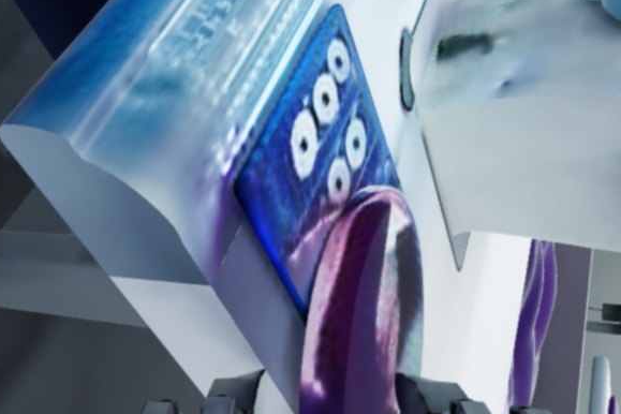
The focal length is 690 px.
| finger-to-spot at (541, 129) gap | 0.197 m |
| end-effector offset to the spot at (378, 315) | right 0.020 m, up 0.013 m, forward 0.042 m |
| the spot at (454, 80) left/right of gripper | right |
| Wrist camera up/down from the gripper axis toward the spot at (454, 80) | up |
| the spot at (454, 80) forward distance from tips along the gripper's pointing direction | 0.155 m |
